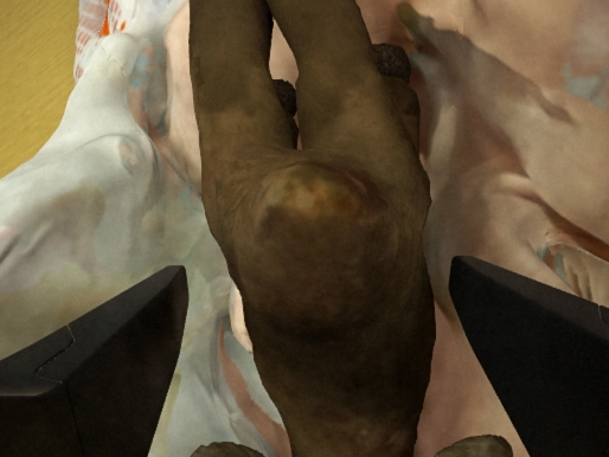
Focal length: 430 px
Input: How far away from the viewer does the brown stuffed toy at (339, 210) sit? (Unit: millimetres)
Output: 67 millimeters.
Input: Relative to point (372, 263), how far back does point (88, 82) sit? (Unit: millimetres)
Output: 86 millimeters.
Input: Work out whether point (249, 101) or point (132, 326) is the more distant one.
Output: Point (249, 101).
Input: From the brown stuffed toy at (339, 210), how far is point (132, 326)? (Unit: millimetres)
Output: 41 millimeters.
Input: Which lies at a shorter distance from the camera: point (264, 146) or point (479, 118)?
Output: Point (264, 146).
Input: How far away does point (314, 71) sit from the point where this was shot? (Unit: millimetres)
Output: 100 millimeters.
